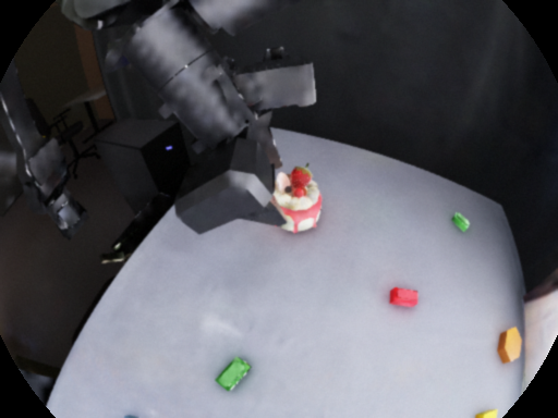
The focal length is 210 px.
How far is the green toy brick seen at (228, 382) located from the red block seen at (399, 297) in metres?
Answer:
around 0.181 m
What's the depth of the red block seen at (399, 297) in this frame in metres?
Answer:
around 0.180 m
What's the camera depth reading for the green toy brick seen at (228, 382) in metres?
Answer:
around 0.130 m
